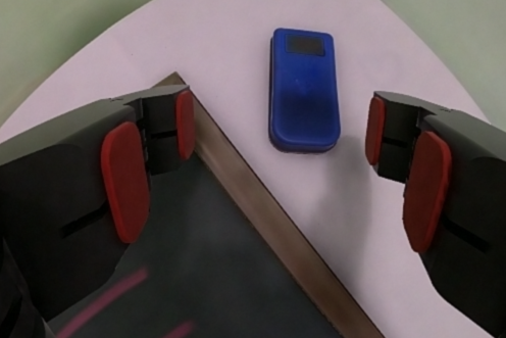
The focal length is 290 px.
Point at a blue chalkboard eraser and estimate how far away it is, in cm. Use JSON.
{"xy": [313, 125], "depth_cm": 21.3}
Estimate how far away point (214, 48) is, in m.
0.235
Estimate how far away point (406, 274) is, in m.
0.228
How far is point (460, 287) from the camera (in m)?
0.064
